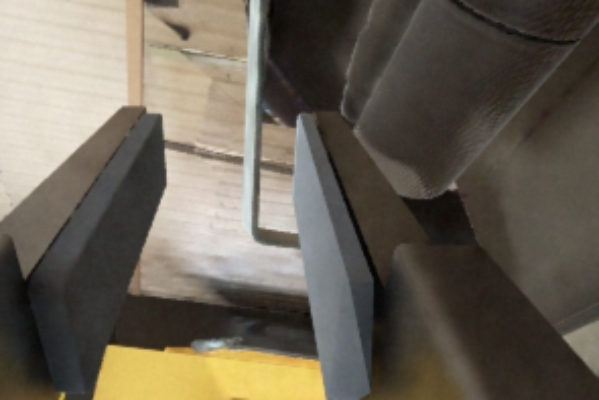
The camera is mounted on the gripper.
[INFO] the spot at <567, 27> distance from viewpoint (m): 0.079
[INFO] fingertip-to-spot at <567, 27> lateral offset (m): 0.063 right
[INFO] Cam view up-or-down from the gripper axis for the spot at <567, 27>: up
